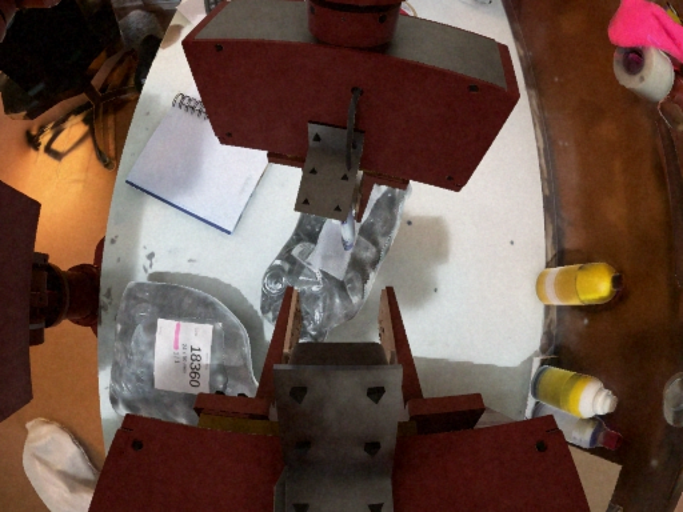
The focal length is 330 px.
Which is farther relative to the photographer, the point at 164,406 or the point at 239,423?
the point at 164,406

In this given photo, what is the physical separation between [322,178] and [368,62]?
0.07 meters

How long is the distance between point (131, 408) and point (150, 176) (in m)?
0.33

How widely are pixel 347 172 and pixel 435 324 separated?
40.2cm

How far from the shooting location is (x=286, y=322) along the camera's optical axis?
135 millimetres

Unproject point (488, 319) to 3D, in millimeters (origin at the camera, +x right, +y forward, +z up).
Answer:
(256, 523, -110)

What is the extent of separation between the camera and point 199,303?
1.232ft

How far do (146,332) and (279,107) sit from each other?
1.107 feet

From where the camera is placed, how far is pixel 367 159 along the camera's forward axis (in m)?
0.16

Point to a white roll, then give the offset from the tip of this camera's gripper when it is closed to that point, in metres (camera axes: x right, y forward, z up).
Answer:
[655, 74], offset (0.334, 0.032, 0.218)

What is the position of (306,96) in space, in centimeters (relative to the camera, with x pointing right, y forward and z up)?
(-1.5, 13.1, 7.0)

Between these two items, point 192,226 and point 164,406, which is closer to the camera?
point 164,406

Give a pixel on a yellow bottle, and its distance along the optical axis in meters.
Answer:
[566,287], 0.463 meters

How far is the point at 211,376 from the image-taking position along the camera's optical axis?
1.162ft

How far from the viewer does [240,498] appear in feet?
0.21

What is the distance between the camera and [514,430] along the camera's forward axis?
80mm

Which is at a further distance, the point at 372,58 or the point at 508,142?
the point at 508,142

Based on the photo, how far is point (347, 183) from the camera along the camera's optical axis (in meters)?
0.16

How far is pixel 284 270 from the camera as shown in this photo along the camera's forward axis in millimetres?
386
